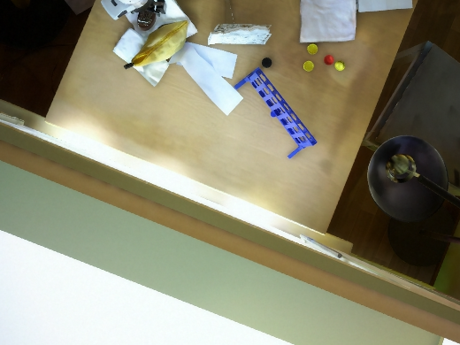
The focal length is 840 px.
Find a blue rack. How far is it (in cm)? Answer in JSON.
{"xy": [266, 98], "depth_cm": 244.2}
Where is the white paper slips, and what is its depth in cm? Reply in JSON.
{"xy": [218, 88], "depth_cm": 252.9}
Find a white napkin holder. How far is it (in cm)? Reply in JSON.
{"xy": [225, 37], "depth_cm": 240.7}
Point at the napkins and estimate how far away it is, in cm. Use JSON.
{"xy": [256, 30], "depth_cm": 238.6}
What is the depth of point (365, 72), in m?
2.602
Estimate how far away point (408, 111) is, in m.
2.862
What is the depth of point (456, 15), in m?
3.418
